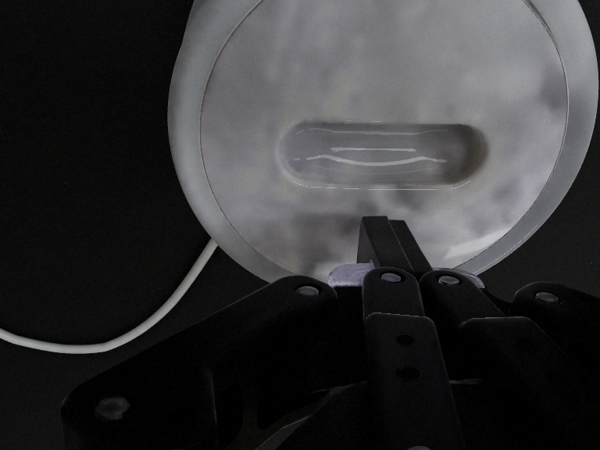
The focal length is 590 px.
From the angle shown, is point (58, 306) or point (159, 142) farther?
point (58, 306)

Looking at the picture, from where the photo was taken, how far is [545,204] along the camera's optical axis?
18.6 centimetres

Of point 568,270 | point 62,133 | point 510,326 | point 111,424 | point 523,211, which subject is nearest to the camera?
point 111,424

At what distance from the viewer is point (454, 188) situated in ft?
0.576

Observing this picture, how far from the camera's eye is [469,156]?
0.179 m

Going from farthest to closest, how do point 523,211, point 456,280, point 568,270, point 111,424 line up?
point 568,270 → point 523,211 → point 456,280 → point 111,424

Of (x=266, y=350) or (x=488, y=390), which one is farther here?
(x=266, y=350)

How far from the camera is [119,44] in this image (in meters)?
0.328

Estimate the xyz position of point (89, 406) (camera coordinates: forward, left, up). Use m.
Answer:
(0.086, 0.031, -0.027)

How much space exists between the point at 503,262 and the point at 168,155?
0.786 feet

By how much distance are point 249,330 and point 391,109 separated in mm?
82

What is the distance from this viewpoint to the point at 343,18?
15.1 centimetres

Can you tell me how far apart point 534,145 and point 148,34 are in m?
0.231

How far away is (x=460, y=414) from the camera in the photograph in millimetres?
92

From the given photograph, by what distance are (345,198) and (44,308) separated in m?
0.330

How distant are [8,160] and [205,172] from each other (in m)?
0.245

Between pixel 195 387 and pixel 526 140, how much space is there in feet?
0.405

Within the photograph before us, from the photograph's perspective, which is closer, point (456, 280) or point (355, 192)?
point (456, 280)

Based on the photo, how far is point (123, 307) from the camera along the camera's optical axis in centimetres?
43.0

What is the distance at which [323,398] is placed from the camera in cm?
12.5

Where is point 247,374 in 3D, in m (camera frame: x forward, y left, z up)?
(0.105, 0.009, -0.027)

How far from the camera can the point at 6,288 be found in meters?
0.416

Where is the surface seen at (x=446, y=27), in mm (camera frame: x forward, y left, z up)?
(154, -37, 50)
